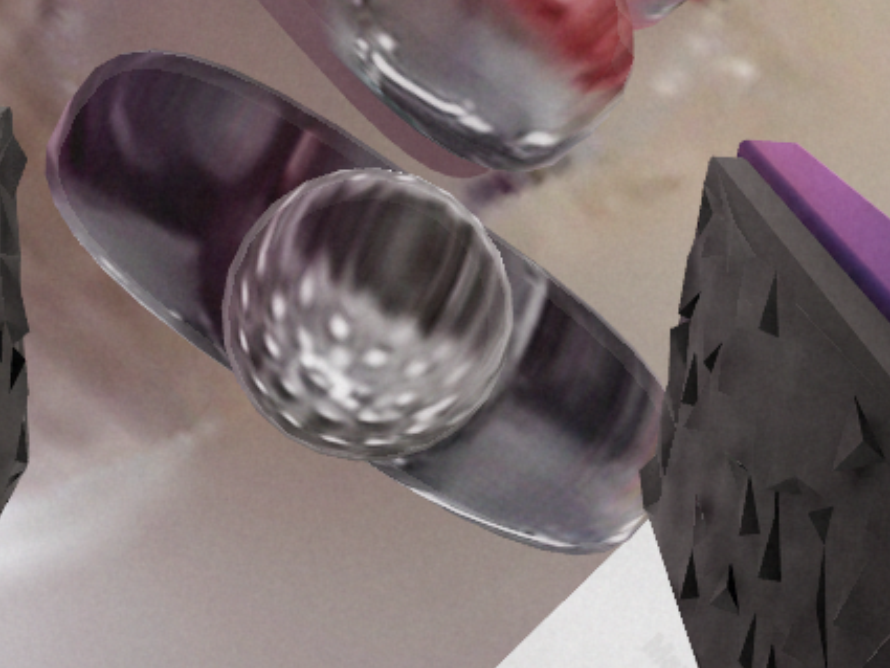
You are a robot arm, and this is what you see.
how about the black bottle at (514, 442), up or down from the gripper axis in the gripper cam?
down

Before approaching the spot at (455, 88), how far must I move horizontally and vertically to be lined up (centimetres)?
right by 0.9, up by 0.5

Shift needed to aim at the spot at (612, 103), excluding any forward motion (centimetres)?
right by 2.5, up by 0.2

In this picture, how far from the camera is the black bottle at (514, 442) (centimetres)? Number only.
13.1

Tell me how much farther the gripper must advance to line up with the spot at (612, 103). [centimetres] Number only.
5.6

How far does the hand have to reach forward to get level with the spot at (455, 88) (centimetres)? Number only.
4.8

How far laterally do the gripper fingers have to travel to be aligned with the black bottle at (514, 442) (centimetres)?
right by 1.5

